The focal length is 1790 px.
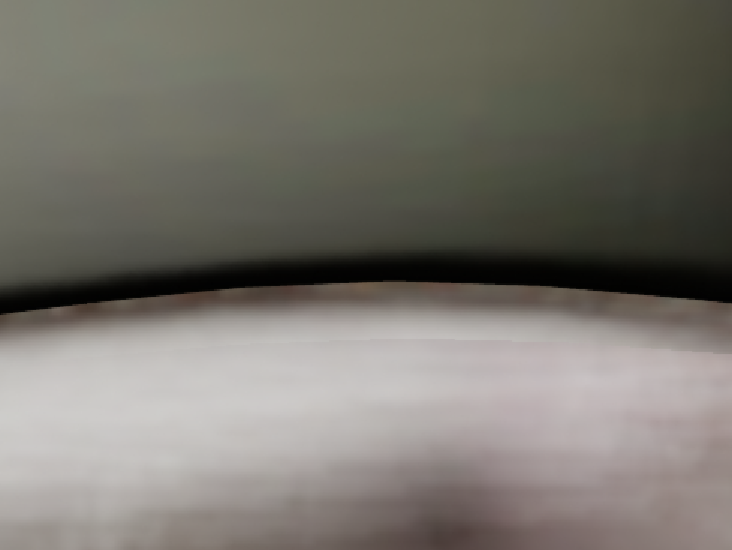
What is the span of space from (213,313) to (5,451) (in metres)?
0.016

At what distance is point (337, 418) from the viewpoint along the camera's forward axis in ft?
0.355

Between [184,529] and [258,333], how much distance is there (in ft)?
0.042

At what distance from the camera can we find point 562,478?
10.9cm

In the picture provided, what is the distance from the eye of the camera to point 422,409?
0.109 m

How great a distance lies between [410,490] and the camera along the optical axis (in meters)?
0.109

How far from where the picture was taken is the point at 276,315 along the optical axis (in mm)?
113

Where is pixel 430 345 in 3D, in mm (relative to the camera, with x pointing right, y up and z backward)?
(4, -4, -110)

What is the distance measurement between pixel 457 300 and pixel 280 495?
0.058 ft

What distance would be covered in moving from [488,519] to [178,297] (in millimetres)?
25

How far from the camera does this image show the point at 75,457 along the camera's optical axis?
4.22 inches

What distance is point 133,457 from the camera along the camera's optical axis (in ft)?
0.352

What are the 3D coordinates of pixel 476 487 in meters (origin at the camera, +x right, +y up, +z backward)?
(0.007, -0.013, -0.109)

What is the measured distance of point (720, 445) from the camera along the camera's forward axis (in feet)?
0.357

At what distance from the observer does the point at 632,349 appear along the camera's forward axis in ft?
0.363

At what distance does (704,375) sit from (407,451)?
0.019m

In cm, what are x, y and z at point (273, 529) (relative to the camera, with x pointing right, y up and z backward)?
(-0.6, -1.5, -10.9)
